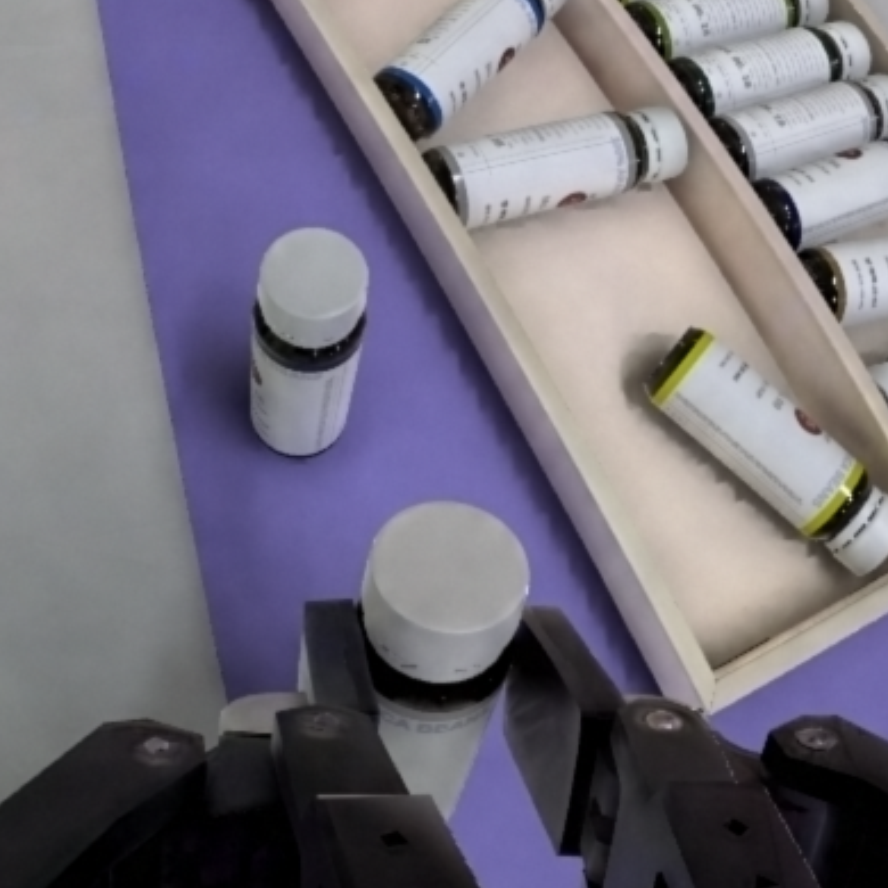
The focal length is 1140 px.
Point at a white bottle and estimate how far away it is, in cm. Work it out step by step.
Location: (301, 397)
Endpoints: (250, 375), (352, 383)
Size in the image = sqrt((352 - 250)**2 + (383 - 375)**2) = 102 px
Physical size ~ 2.3 cm
Depth = focal length * physical size / size in the image = 1140 * 2.3 / 102 = 25.7 cm
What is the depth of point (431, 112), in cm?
30.0
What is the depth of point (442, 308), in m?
0.30
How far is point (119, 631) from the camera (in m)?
0.28
